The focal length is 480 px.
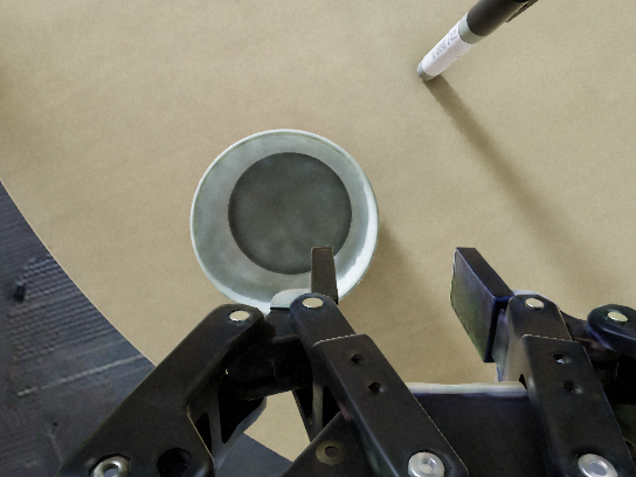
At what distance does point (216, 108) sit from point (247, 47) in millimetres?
44

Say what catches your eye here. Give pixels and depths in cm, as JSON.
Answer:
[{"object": "marker", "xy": [456, 40], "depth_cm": 23.4}]

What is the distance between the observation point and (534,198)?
32.6 cm

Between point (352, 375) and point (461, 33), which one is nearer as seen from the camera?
point (352, 375)

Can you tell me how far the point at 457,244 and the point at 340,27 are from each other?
0.165m

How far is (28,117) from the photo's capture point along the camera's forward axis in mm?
310

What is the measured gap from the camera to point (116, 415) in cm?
8.5

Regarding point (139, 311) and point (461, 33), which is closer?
point (461, 33)

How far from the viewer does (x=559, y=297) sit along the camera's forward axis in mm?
335

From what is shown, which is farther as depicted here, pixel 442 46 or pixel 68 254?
pixel 68 254

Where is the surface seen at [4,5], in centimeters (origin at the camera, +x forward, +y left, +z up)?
(30.1, 20.3, 15.1)

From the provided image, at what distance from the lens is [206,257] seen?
0.236m

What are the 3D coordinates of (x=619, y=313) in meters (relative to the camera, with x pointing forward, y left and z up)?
(0.120, -0.075, -0.019)

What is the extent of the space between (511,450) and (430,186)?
25.5 centimetres

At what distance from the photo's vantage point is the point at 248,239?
31.8 centimetres

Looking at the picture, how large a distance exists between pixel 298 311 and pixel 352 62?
0.237 meters

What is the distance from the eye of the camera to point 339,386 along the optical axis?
0.289 feet

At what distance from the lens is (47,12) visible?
302mm
